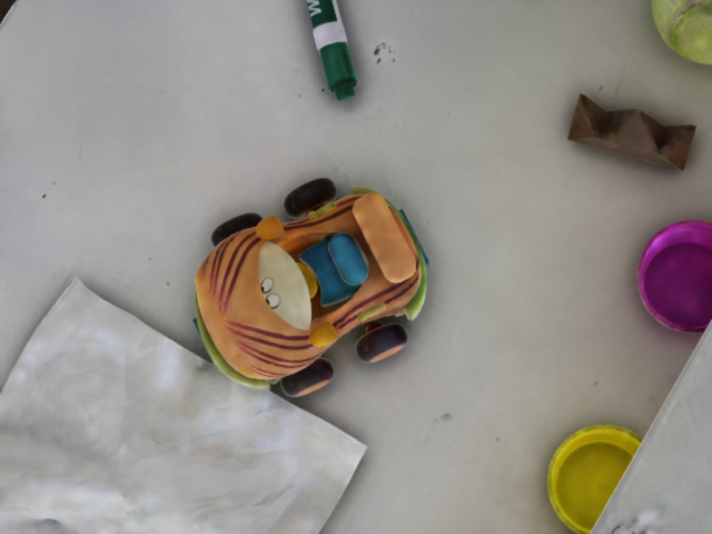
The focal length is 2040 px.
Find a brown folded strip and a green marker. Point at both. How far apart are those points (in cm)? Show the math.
Brown folded strip: at (636, 141), depth ≈ 107.2 cm
Green marker: at (334, 31), depth ≈ 109.2 cm
Gap across the image ≈ 17.0 cm
Depth gap = 109.2 - 107.2 = 2.0 cm
Total distance = √(gap across the image² + depth gap²) = √(17.0² + 2.0²) = 17.1 cm
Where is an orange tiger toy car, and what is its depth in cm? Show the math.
Location: (368, 254)
Edge pixels: (202, 339), (416, 236)
Size in the image = √((416 - 202)² + (339 - 236)²) = 237 px
Real size ≈ 12.3 cm
Depth = focal length · real size / size in the image = 2040 · 12.3 / 237 = 105.9 cm
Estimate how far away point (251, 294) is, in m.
1.02
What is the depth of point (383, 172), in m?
1.09
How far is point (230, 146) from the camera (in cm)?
109.9
